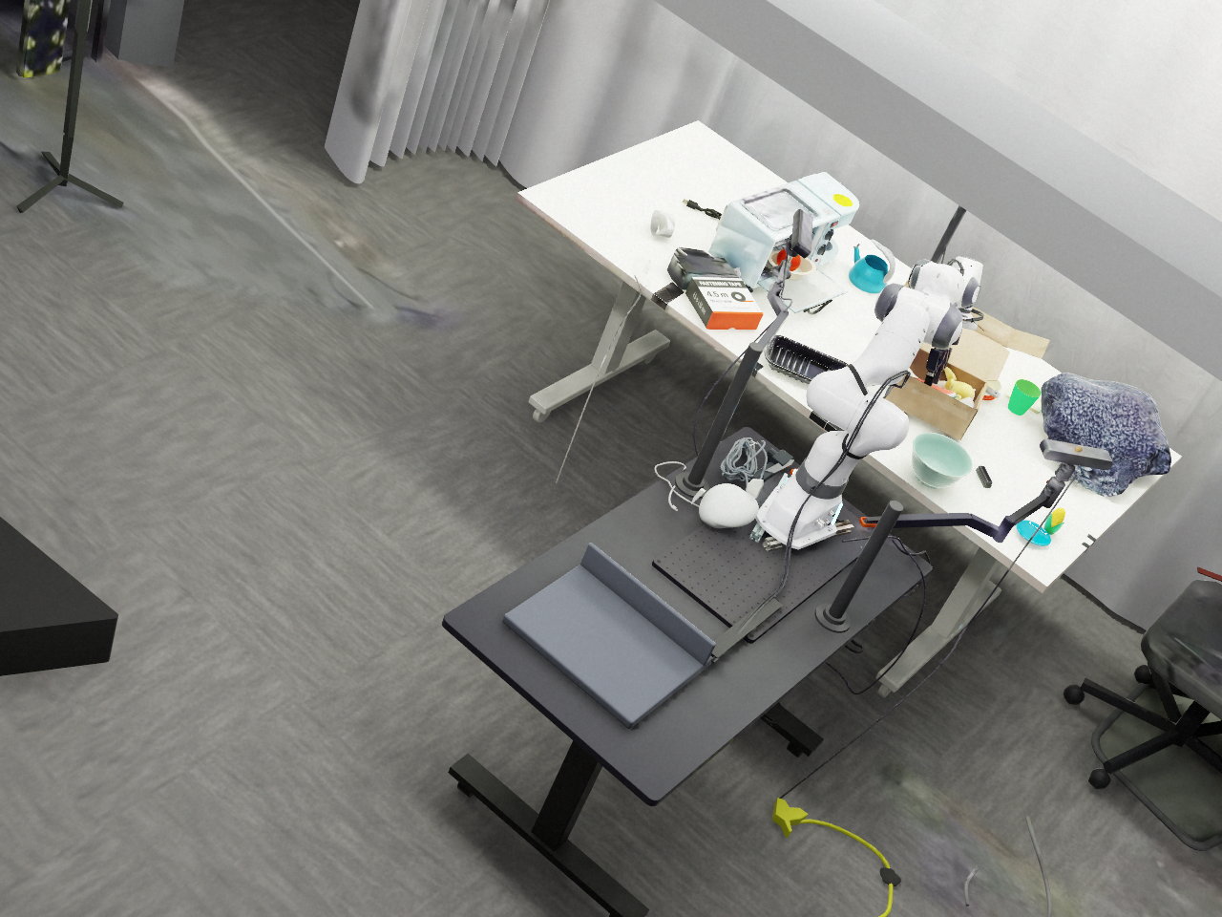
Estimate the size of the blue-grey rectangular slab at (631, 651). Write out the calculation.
Physical size: about 37.2 cm
Edges: (551, 583), (677, 690)
Size in pixels = sqrt((677 - 551)^2 + (690 - 583)^2) = 165 px
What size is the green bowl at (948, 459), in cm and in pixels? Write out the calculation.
Physical size: about 16.3 cm
Edges: (911, 460), (971, 460)
Size in pixels = 971 - 911 = 60 px
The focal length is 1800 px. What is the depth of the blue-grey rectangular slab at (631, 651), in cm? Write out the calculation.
Distance from the camera = focal length * physical size / size in pixels = 1800 * 37.2 / 165 = 405.8 cm
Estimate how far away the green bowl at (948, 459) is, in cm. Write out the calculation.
Distance from the camera = focal length * physical size / size in pixels = 1800 * 16.3 / 60 = 489.0 cm
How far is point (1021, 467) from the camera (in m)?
4.87
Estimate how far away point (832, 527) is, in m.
4.41
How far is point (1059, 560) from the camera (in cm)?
461.1
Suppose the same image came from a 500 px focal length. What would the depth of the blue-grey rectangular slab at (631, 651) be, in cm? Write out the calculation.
Distance from the camera = focal length * physical size / size in pixels = 500 * 37.2 / 165 = 112.7 cm
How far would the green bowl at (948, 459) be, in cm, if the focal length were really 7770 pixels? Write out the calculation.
Distance from the camera = focal length * physical size / size in pixels = 7770 * 16.3 / 60 = 2110.8 cm
